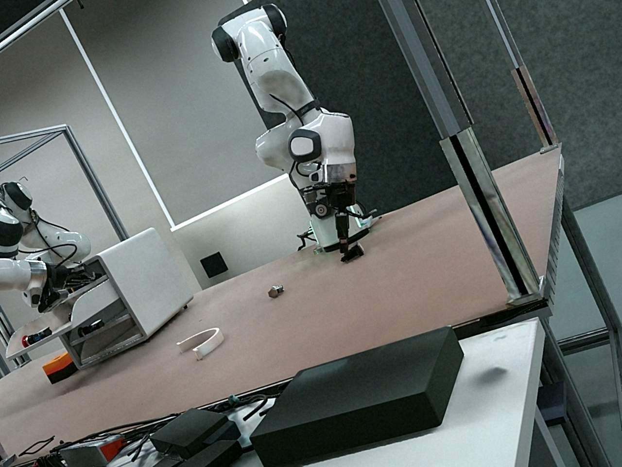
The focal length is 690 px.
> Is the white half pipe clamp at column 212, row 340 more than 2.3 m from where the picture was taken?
No
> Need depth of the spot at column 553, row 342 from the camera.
1.03 m
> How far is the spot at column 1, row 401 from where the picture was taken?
2.32 m
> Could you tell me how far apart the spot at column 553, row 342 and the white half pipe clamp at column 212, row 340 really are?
0.80 m
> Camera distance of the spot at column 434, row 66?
0.91 m
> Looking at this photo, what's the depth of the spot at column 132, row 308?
2.04 m
